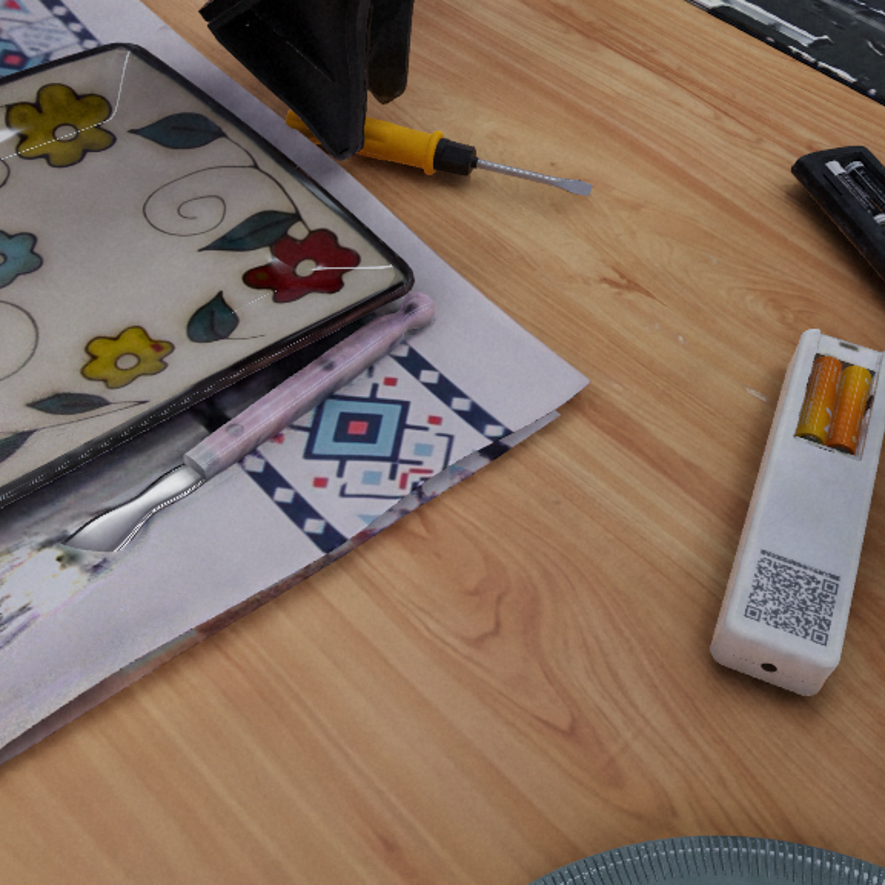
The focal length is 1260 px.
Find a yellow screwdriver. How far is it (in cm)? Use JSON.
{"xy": [395, 149], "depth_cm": 55.9}
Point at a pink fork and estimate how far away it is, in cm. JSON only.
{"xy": [269, 420], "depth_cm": 44.9}
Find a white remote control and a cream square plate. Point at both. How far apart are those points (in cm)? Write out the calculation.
White remote control: at (801, 497), depth ~ 42.1 cm
Cream square plate: at (122, 238), depth ~ 51.1 cm
Offset across the image ~ 26.3 cm
Depth offset = 51.1 - 42.1 = 9.0 cm
Straight-line distance = sqrt(offset across the image**2 + depth offset**2) = sqrt(26.3**2 + 9.0**2) = 27.8 cm
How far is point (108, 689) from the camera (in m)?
0.387
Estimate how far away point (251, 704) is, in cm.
38.7
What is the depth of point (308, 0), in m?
0.500
